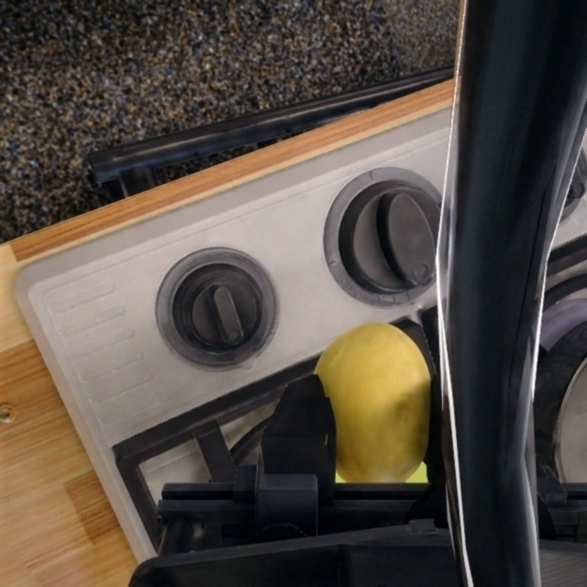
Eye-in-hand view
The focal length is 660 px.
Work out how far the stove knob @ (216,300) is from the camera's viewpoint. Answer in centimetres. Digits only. 24.0
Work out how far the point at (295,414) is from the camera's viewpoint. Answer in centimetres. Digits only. 15.3
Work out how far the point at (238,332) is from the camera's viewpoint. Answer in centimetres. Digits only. 24.4
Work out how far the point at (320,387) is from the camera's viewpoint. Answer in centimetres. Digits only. 16.7
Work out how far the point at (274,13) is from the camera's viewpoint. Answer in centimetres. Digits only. 79.0
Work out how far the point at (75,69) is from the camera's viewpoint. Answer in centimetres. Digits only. 73.5
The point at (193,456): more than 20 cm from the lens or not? Yes.
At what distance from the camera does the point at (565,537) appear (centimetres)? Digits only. 13.4
